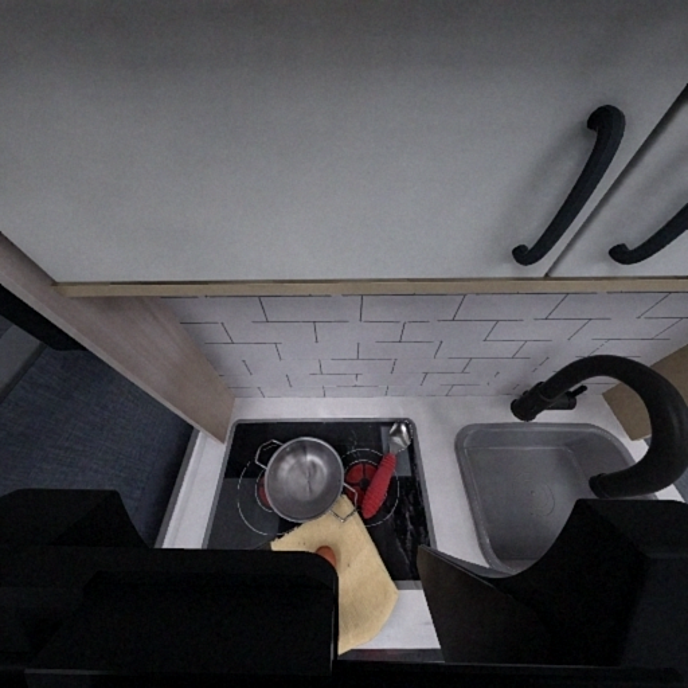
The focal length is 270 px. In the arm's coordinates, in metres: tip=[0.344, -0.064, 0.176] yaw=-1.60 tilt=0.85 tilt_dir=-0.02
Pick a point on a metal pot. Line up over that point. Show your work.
Metal pot: at (304, 484)
Where the gripper would land: (345, 545)
Error right in the image ≈ -0.056 m
Error up in the image ≈ 0.063 m
Image right, in the arm's axes = (cos(yaw), sin(yaw)) = (cos(-1.60), sin(-1.60)) = (-0.029, -1.000)
Image up, in the arm's axes = (-sin(yaw), cos(yaw)) = (1.000, -0.029)
Move = error right × image right + error up × image up = -0.056 × (-0.029, -1.000) + 0.063 × (1.000, -0.029) = (0.065, 0.054) m
New position = tip + move = (0.344, -0.064) + (0.065, 0.054) = (0.409, -0.010) m
Length of the move = √(0.065² + 0.054²) = 0.085 m
Lined up to begin with (within 0.02 m)? 0.085 ≥ 0.02, so no
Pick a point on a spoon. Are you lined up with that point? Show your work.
Spoon: at (399, 434)
Where the gripper would land: (345, 545)
Error right in the image ≈ 0.078 m
Error up in the image ≈ 0.131 m
Image right, in the arm's axes = (cos(yaw), sin(yaw)) = (cos(-1.60), sin(-1.60)) = (-0.029, -1.000)
Image up, in the arm's axes = (-sin(yaw), cos(yaw)) = (1.000, -0.029)
Move = error right × image right + error up × image up = 0.078 × (-0.029, -1.000) + 0.131 × (1.000, -0.029) = (0.129, -0.082) m
New position = tip + move = (0.344, -0.064) + (0.129, -0.082) = (0.473, -0.146) m
Length of the move = √(0.129² + (-0.082)²) = 0.153 m
Lined up (within 0.02 m)? 0.153 ≥ 0.02, so no
